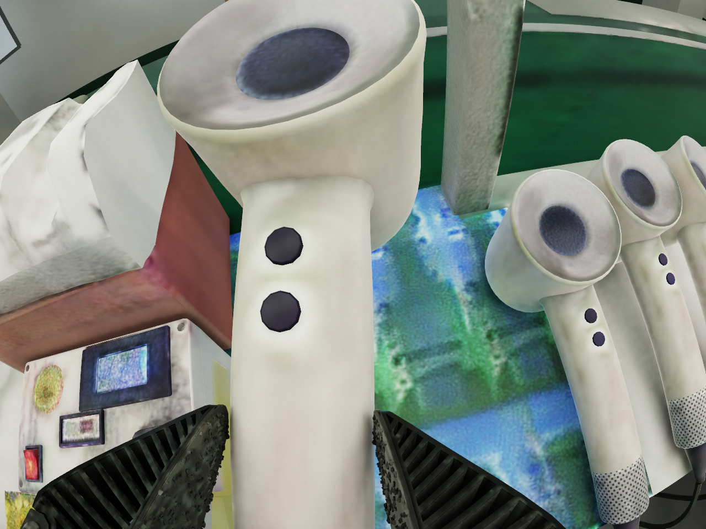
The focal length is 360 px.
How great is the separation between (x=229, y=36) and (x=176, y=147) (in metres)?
0.206

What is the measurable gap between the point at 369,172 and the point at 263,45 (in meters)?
0.057

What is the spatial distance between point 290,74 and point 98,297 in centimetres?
20.3

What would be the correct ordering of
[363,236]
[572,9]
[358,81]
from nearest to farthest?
1. [358,81]
2. [363,236]
3. [572,9]

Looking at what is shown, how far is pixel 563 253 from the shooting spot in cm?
19.9

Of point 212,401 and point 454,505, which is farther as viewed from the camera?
point 212,401

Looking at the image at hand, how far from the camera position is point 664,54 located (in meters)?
0.539

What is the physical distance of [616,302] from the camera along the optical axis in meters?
0.267

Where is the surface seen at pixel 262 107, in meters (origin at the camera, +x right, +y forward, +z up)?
(-0.023, 0.084, 0.040)

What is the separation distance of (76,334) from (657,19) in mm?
1559

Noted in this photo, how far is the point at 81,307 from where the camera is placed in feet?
0.673

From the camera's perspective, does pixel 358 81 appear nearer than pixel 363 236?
Yes

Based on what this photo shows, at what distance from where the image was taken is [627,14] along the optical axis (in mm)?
686

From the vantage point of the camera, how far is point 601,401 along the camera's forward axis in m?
0.178

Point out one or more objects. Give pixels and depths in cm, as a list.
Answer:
- grey metal post (483, 114): 24.7 cm

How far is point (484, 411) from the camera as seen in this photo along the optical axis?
24.2cm

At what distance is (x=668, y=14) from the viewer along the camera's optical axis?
28.91 inches

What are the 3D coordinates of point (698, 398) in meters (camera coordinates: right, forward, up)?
(0.253, 0.168, -0.098)
